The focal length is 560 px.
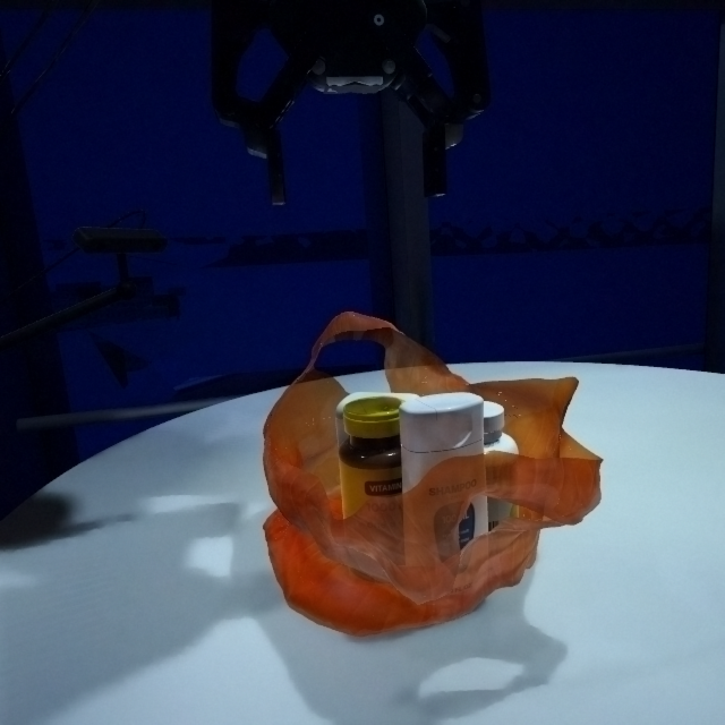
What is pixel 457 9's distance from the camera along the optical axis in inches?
11.70

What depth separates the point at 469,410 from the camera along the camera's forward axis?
0.957ft

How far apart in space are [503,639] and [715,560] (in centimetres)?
15.8

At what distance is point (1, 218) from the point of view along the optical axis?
1.316 metres

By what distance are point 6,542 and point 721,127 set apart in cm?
174.3

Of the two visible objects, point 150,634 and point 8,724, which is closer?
point 8,724

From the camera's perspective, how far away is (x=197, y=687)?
0.271 metres

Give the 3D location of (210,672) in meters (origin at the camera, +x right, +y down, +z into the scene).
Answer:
(-0.076, 0.155, 0.280)

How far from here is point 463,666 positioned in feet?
0.898

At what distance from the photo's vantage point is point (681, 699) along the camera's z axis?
9.71 inches

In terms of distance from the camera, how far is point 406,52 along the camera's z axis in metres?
0.293

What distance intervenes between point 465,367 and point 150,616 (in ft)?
2.211

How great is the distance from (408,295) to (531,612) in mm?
1119

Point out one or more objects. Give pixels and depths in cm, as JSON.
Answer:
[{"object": "orange plastic bag", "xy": [369, 547], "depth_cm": 25.6}]

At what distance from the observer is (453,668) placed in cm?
27.3

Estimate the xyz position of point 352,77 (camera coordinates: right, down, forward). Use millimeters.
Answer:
(-5, -151, 297)

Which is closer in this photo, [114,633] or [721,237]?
[114,633]

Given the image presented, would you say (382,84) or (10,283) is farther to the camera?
(10,283)
